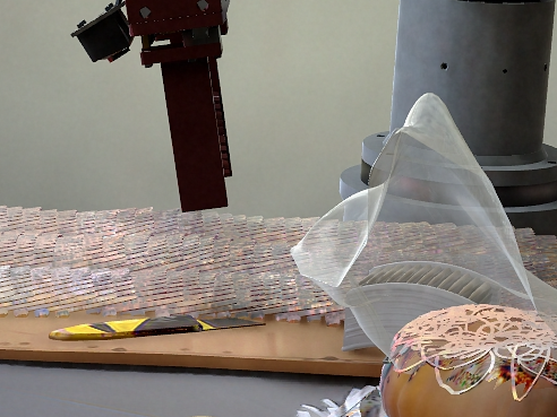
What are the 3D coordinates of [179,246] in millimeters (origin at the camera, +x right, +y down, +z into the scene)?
(-54, 21, 1378)

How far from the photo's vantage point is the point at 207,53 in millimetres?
1161

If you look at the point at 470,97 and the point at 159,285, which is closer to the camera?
the point at 159,285

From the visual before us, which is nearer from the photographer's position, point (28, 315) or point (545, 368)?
point (545, 368)

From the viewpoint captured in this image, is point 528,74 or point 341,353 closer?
point 341,353

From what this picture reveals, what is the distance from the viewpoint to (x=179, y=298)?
50.78 inches

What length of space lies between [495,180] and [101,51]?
1.401 ft

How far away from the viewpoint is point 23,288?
128.4 centimetres

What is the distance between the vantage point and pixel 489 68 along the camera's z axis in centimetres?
158.5

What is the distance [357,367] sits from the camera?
1221 millimetres

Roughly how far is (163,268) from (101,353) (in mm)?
123

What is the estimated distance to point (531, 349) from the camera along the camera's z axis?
42.93 inches

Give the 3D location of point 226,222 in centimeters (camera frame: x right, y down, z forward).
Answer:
(-3.0, 0.8, 145.1)

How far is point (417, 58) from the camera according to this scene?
1601mm

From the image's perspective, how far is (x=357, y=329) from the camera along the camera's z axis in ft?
4.062

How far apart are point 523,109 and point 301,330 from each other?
375mm

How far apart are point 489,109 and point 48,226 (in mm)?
320
